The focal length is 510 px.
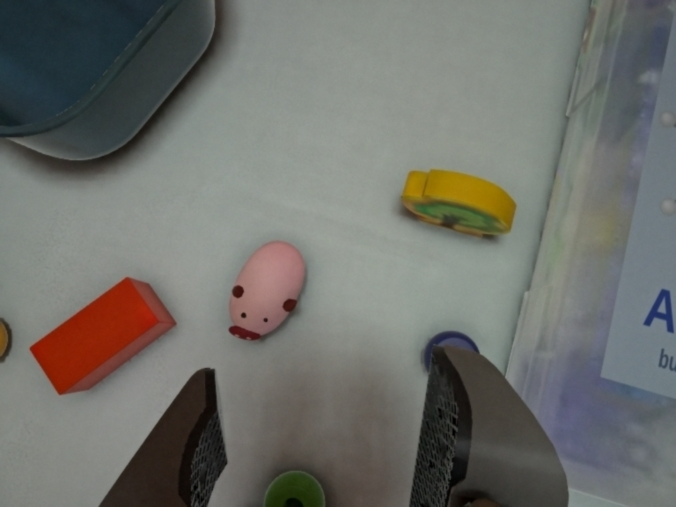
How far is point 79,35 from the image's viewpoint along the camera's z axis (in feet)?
1.036

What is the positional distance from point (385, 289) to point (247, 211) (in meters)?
0.091

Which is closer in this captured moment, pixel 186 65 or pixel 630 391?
pixel 630 391

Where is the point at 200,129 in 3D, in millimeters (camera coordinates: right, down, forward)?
(-83, -74, 307)

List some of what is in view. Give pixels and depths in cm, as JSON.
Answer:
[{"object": "green bead", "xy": [297, 485], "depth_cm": 25.5}, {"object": "pink toy pig", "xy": [256, 305], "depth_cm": 25.9}, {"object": "red block", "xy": [122, 326], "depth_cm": 25.8}]

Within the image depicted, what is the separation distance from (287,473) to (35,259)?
7.37 inches

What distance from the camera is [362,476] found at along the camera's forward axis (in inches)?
10.74

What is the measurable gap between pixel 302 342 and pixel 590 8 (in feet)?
0.889

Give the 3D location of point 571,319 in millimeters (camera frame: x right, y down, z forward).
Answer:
(107, 30, 235)

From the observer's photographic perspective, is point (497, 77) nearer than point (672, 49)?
No

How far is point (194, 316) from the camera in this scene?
288mm

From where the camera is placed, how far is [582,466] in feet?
0.735

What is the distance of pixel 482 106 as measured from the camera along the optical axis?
0.308 metres

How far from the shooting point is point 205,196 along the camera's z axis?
300 mm

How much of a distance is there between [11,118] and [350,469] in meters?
0.282

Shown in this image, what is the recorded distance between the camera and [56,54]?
12.36 inches

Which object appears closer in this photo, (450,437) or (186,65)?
(450,437)

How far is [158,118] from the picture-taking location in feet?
1.013
